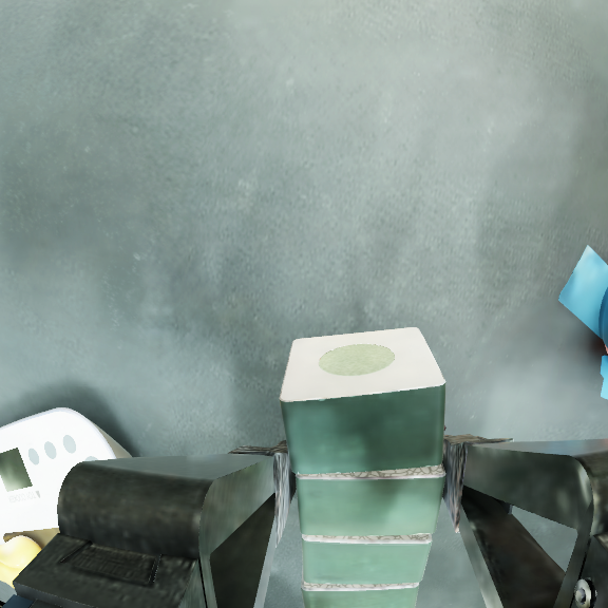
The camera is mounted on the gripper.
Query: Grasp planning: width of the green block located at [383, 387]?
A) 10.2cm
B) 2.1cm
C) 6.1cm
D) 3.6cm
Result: D)
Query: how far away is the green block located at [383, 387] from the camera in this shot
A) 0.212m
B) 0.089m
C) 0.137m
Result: B)
